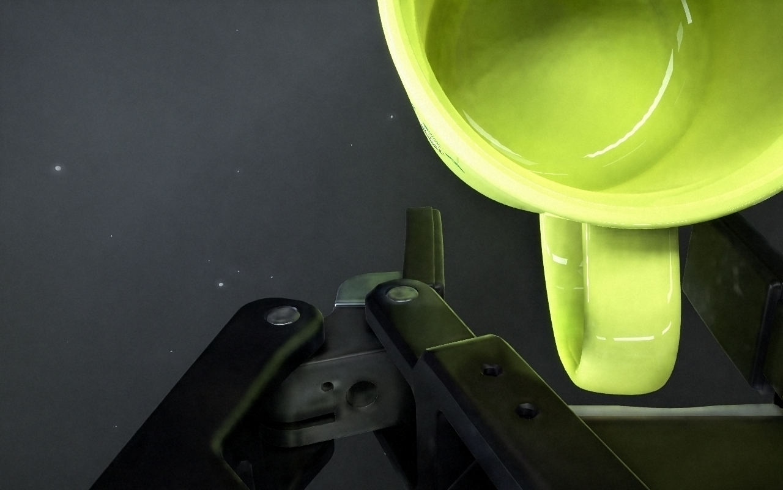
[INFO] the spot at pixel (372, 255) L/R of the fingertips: left
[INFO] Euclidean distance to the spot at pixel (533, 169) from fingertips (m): 0.04
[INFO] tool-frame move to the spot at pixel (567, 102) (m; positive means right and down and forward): [0.01, -0.02, 0.05]
